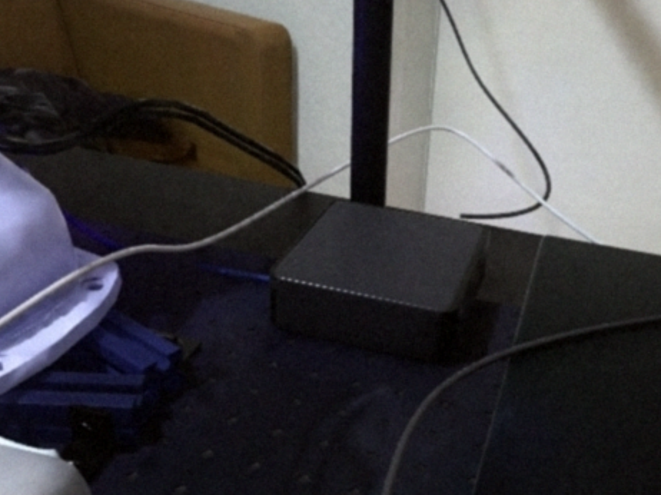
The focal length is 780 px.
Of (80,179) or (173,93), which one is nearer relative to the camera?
(80,179)

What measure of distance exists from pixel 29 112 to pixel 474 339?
1030 millimetres

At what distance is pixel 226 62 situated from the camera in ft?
4.547

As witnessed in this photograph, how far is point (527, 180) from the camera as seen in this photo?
4.248 feet

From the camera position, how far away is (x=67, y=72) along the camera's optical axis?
1681mm

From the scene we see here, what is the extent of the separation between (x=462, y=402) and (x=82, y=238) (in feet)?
1.016

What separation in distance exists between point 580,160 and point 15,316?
1.004 m

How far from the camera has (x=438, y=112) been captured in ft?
4.501

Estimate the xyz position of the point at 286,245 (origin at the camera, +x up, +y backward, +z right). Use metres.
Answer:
(0.002, -0.604, -0.033)

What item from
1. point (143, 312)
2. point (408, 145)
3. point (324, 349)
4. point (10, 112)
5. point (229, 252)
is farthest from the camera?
point (408, 145)

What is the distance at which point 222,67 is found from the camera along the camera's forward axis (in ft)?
4.590

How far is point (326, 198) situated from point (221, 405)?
293 mm

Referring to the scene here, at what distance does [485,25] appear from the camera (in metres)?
1.245

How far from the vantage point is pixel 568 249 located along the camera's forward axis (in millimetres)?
423

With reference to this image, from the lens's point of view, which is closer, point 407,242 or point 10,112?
point 407,242

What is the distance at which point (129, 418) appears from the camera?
38.6 cm

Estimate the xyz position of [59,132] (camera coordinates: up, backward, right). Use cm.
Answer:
(18.0, -127.1, -42.1)

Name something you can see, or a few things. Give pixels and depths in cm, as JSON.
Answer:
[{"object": "small computer", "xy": [402, 292], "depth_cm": 45.1}]
